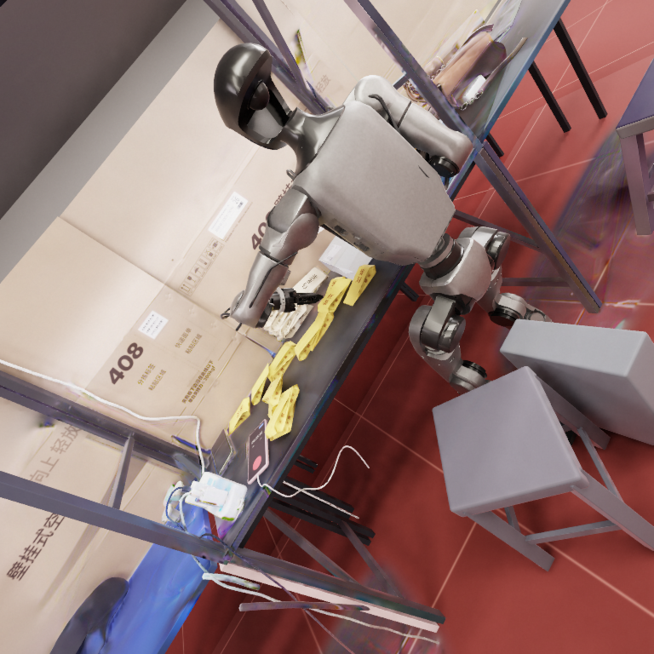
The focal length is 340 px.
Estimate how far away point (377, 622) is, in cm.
117.3
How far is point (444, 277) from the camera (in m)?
0.712
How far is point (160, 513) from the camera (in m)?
1.026
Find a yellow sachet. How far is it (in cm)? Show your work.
Position in the image: (325, 304)
Edges: (323, 312), (346, 278)
Apparent span = √((346 − 323)² + (312 − 278)²) = 41 px
Actual span ≈ 12.3 cm
Depth = focal length × actual span ÷ apparent span = 340 × 12.3 ÷ 41 = 102.0 cm
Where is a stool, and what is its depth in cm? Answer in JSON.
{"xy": [500, 447], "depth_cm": 74.0}
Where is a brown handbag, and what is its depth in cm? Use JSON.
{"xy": [480, 58], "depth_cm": 98.8}
